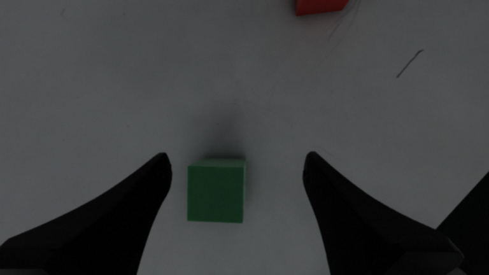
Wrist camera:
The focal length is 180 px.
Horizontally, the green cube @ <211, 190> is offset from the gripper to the left.
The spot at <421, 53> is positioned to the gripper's right.
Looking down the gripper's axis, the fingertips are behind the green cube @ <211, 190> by 2 cm.
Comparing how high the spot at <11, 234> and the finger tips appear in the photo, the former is lower.
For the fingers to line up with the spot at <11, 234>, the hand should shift 28 cm to the left.
